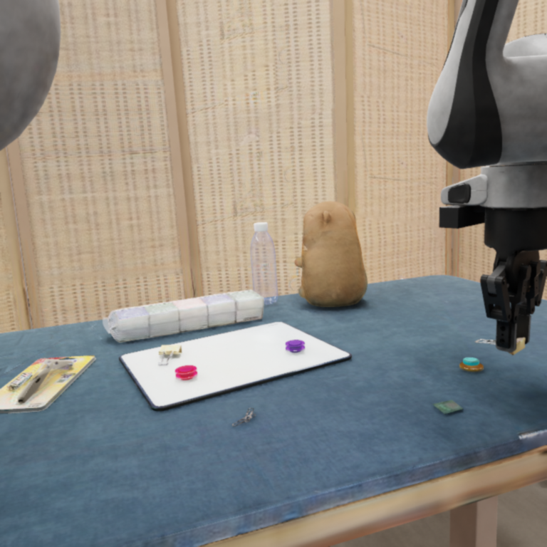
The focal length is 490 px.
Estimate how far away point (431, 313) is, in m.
0.940
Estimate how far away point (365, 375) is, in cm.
66.9
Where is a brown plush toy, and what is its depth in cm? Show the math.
Pixel: (321, 265)
Endpoints: (322, 202), (335, 306)
Size in pixels = √((335 − 322)² + (306 − 202)²) = 105 px
Actual size ≈ 21.5 cm
Depth = focal length × actual size / size in pixels = 490 × 21.5 / 105 = 100.3 cm
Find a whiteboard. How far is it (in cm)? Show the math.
Pixel: (264, 345)
Endpoints: (135, 384), (328, 343)
Size in pixels = √((328 − 135)² + (384 − 343)²) = 197 px
Actual size ≈ 30.3 cm
Depth = focal length × actual size / size in pixels = 490 × 30.3 / 197 = 75.4 cm
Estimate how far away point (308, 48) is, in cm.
139.6
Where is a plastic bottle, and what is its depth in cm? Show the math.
Pixel: (266, 251)
Endpoints: (261, 231), (266, 304)
Size in pixels = √((266 − 261)² + (304 − 231)²) = 73 px
Actual size ≈ 15.9 cm
Depth = focal length × actual size / size in pixels = 490 × 15.9 / 73 = 106.7 cm
